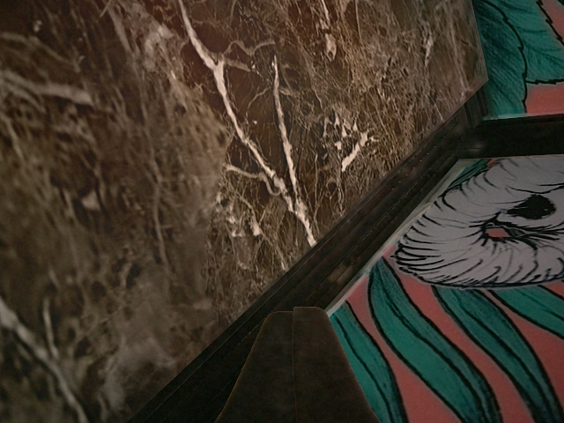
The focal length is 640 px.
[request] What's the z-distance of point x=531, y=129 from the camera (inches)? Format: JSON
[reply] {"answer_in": 24}
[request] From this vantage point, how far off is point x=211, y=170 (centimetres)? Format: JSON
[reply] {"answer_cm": 33}
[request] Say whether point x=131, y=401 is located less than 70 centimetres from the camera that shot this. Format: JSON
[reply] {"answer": true}
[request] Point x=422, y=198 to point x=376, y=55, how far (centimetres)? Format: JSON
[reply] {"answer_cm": 18}
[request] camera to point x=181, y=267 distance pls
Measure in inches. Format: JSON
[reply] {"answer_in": 13}
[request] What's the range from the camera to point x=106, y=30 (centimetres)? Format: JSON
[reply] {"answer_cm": 29}
